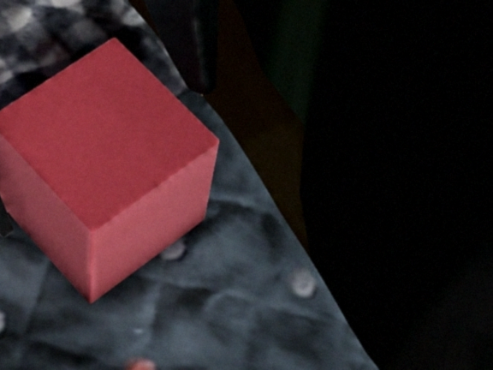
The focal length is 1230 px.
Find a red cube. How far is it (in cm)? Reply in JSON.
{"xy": [110, 146], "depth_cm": 36.7}
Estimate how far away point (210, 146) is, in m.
0.369
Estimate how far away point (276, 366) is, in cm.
38.8
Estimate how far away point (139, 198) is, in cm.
35.9
